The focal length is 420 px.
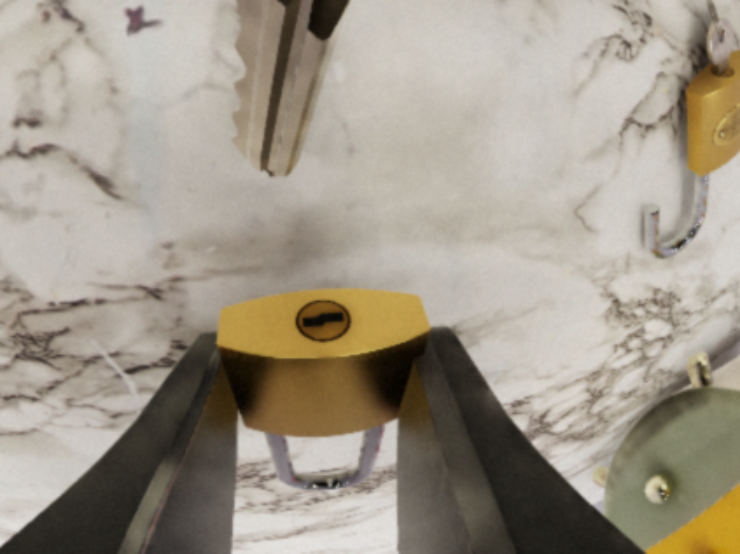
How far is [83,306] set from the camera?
0.088m

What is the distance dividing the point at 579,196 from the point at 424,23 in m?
0.068

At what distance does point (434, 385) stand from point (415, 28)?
0.064 meters

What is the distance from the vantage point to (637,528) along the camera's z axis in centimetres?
25.1

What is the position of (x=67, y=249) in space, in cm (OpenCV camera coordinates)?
(-6.8, -0.5, 7.8)

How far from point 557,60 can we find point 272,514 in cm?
22.4

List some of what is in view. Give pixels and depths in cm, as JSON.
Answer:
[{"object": "brass padlock", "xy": [289, 338], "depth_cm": 5.7}]

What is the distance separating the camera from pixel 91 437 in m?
0.121

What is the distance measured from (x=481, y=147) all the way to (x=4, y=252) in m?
0.117

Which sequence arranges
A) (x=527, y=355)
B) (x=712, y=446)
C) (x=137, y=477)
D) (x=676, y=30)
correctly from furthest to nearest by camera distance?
(x=712, y=446), (x=527, y=355), (x=676, y=30), (x=137, y=477)

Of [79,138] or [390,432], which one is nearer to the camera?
[79,138]

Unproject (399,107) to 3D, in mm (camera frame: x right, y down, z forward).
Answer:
(6, -34, 80)

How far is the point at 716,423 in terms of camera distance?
7.73 inches

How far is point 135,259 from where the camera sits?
85mm

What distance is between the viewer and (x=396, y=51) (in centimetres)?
7.3

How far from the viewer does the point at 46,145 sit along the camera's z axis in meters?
0.063

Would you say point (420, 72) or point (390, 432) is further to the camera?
point (390, 432)

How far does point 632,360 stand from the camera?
0.636 feet
